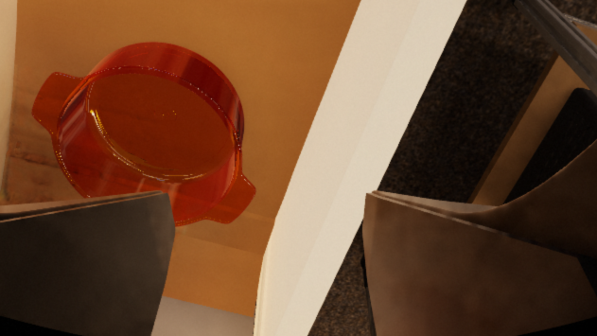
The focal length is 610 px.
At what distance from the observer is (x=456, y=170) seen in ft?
2.719

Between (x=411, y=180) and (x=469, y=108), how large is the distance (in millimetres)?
127

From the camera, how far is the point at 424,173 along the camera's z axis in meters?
0.832

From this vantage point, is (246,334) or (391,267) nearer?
(391,267)

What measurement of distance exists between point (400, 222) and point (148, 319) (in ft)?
0.168

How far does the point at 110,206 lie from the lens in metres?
0.089

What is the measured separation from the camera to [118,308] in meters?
0.094

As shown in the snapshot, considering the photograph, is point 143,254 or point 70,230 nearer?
point 70,230

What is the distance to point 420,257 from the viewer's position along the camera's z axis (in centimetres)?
7.6

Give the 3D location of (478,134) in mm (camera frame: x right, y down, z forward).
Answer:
(234, -43, 798)

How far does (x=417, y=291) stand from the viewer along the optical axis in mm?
78

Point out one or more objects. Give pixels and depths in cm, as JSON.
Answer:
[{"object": "clear orange bowl", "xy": [123, 103], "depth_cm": 30.4}]

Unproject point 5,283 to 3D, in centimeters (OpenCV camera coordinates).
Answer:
(-2.9, 1.1, 6.0)

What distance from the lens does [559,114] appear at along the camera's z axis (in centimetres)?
58.2

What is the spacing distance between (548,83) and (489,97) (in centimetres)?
19.7

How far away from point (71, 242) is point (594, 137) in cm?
52.5

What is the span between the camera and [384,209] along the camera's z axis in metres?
0.099

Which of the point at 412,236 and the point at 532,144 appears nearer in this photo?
the point at 412,236
